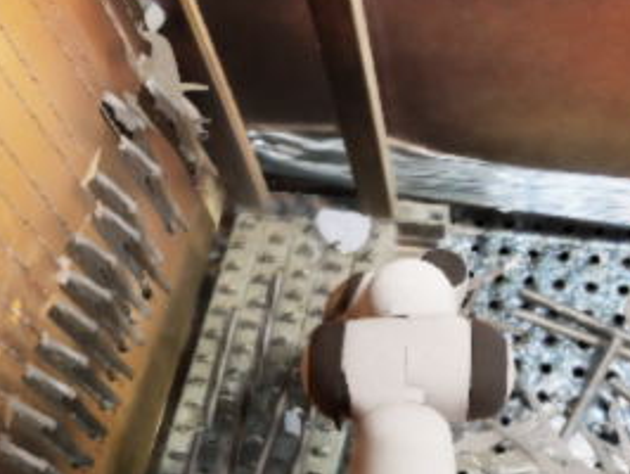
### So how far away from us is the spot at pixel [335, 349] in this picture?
1.03 meters.

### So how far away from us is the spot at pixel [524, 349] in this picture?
1.69 meters.

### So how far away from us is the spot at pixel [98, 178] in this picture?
1.25 meters.

